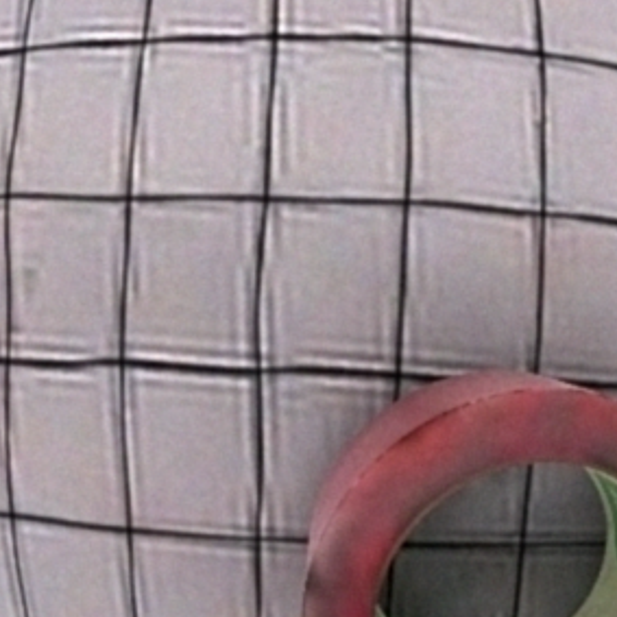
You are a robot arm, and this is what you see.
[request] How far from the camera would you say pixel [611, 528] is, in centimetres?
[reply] Depth: 17.6 centimetres.
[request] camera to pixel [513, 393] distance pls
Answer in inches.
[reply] Estimated at 5.4 inches.
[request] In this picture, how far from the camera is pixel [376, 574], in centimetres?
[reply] Maybe 13.8 centimetres.
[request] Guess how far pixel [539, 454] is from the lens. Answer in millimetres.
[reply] That's 137 millimetres.
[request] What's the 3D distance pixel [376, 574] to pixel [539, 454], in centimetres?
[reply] 4.5 centimetres or so.
